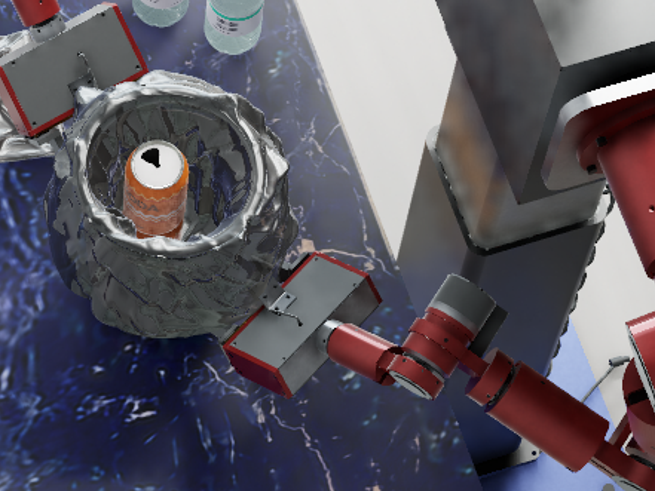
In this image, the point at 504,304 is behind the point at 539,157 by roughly 0.54 metres.
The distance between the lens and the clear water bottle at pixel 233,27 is 3.79 metres.
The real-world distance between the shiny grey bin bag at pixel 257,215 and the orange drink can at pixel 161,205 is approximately 0.11 metres.
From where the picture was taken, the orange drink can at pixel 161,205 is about 3.55 metres away.
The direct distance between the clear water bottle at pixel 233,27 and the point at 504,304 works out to 0.46 metres.
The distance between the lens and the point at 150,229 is 3.61 metres.
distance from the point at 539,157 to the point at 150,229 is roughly 0.46 metres
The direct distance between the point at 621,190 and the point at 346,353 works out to 0.39 metres.
